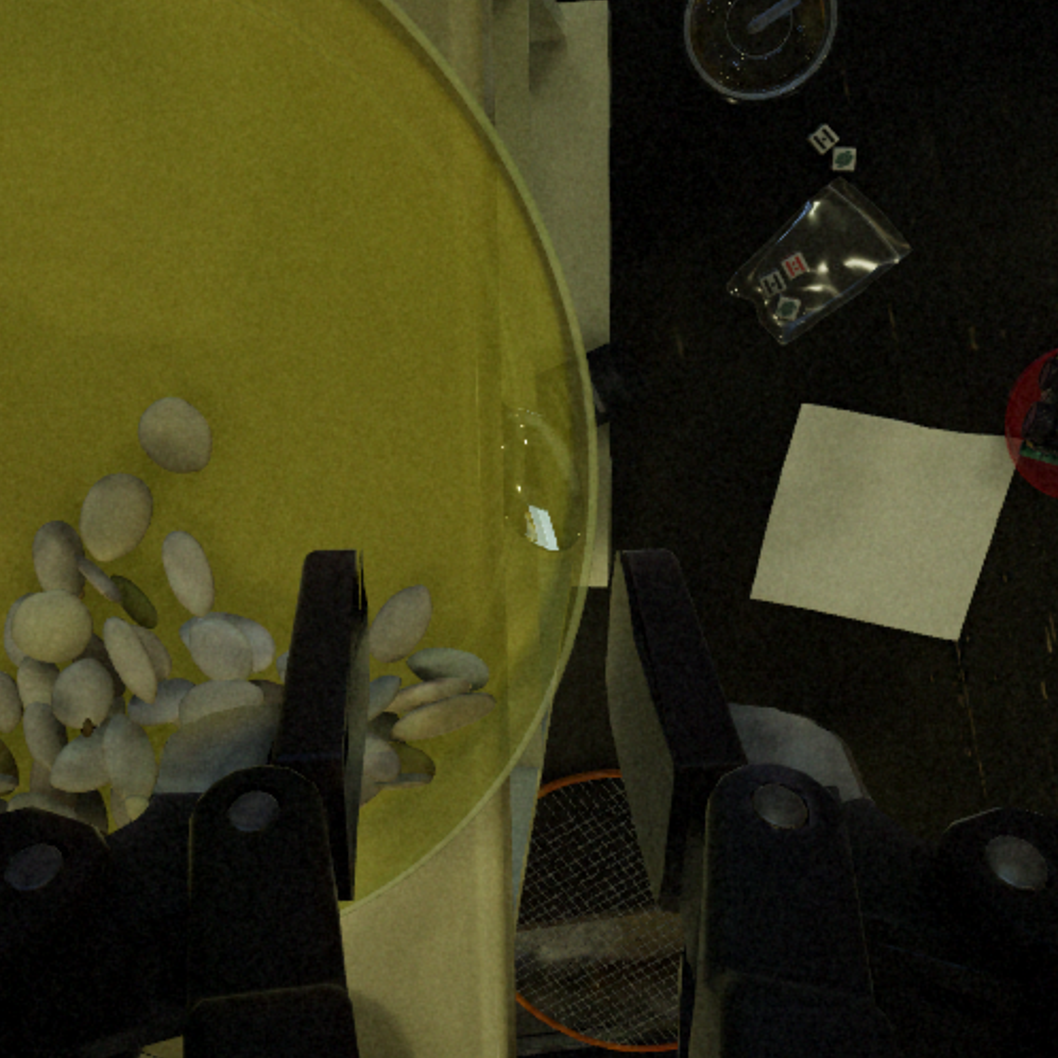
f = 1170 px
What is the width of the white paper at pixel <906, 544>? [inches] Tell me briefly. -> It measures about 6.5 inches.
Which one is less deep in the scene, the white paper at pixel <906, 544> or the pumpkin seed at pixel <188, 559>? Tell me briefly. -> the pumpkin seed
